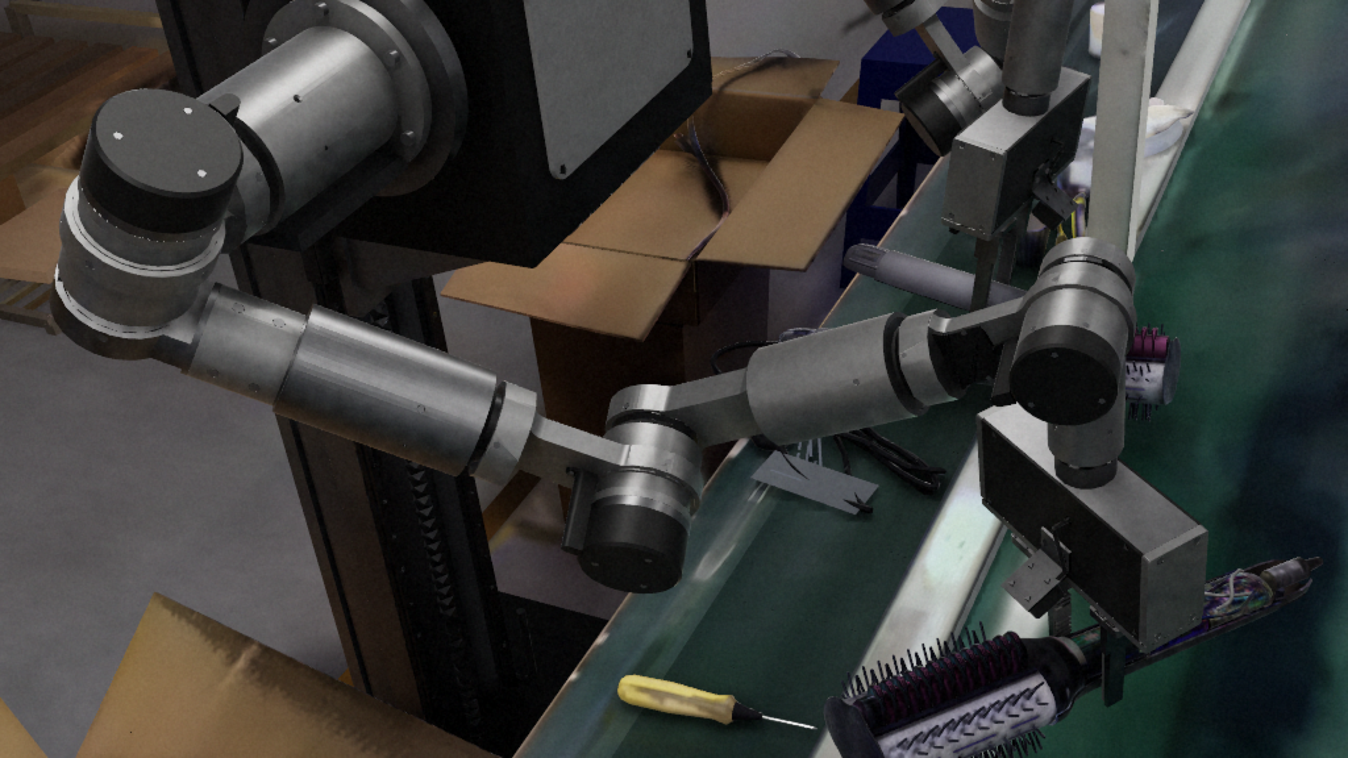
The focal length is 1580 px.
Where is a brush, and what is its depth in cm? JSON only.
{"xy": [1001, 708], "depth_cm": 97.1}
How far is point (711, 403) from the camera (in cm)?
93.2
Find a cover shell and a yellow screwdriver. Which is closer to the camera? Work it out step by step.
Cover shell: at (862, 255), depth ≈ 138.7 cm
Yellow screwdriver: at (675, 696), depth ≈ 115.0 cm
Comparison: 115.0 < 138.7
Answer: yellow screwdriver
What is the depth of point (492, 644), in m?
1.621
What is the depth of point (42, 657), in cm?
236.2
